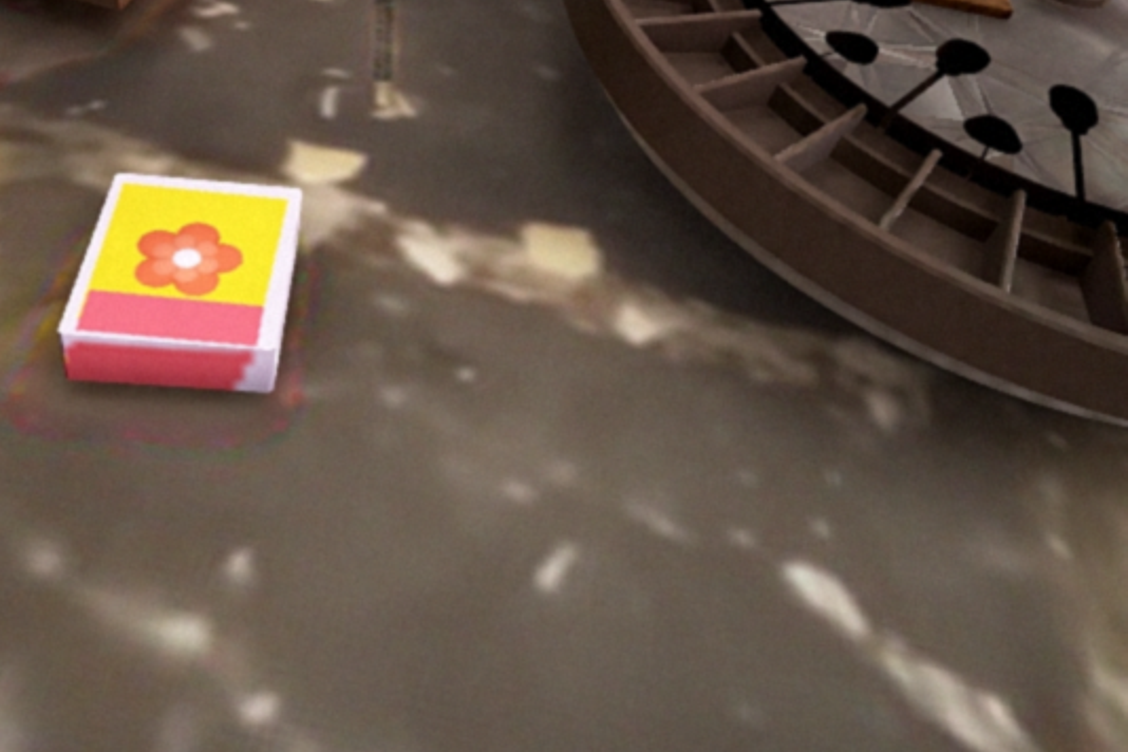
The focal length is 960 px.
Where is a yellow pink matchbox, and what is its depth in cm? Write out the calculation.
Position in the image: (155, 243)
Opposite edges: (78, 274), (289, 293)
Size in pixels = sqrt((289 - 78)^2 + (293 - 274)^2) = 212 px
Actual size: about 2.9 cm
Distance = focal length * actual size / size in pixels = 960 * 2.9 / 212 = 13.1 cm
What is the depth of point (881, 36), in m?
0.158
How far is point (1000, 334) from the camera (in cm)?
12.7
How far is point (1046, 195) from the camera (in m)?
0.141
